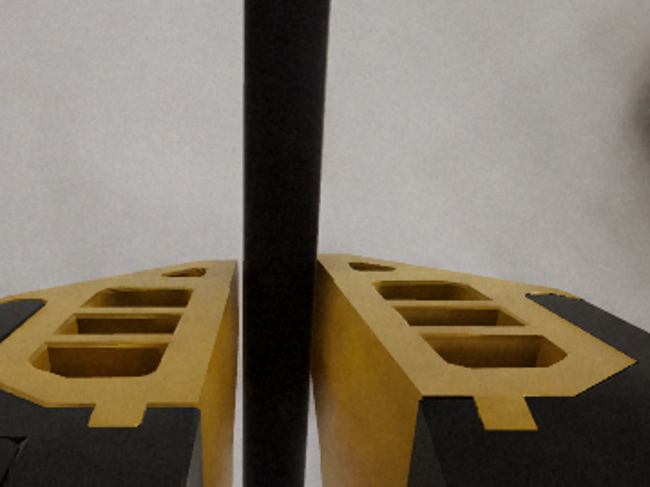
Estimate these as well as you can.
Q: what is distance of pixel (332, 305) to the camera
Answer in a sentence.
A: In this image, the depth of pixel (332, 305) is roughly 4.0 inches.
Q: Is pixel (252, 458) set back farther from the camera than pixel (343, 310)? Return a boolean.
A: true
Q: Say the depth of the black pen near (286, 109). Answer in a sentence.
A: As far as I can tell, the black pen near (286, 109) is 3.9 inches from the camera.
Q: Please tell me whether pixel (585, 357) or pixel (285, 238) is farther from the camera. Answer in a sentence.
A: From the camera's viewpoint, the farther of pixel (585, 357) and pixel (285, 238) is pixel (285, 238).
